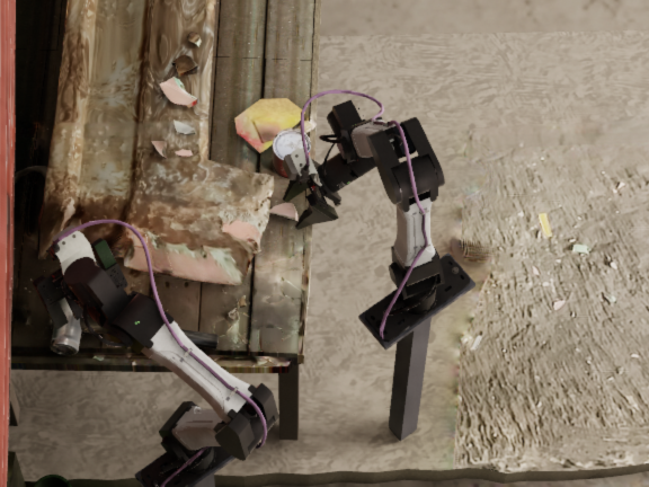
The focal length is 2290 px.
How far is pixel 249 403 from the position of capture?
361.1 centimetres

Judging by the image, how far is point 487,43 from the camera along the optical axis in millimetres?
5206

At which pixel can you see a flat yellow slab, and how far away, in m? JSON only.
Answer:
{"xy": [259, 130], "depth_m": 4.325}

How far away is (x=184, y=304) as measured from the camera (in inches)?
164.42

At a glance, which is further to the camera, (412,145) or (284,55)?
(284,55)

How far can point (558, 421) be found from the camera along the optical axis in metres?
4.791

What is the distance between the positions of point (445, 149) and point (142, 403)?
89.9cm

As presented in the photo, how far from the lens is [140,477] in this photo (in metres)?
4.014

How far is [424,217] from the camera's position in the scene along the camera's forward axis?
390.2cm

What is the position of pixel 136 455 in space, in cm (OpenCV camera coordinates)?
(-38.7, 43.8, 471.3)

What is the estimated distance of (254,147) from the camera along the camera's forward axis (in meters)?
4.307

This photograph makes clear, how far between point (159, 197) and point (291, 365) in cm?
40.4

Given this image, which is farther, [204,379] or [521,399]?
[521,399]

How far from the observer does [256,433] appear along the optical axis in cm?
367.1

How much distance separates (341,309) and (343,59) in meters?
0.626

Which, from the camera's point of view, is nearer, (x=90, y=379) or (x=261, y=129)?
(x=261, y=129)

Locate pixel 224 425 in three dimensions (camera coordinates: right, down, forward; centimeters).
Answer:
(-16.1, 29.3, 367.9)

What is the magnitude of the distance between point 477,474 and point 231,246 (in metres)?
0.983
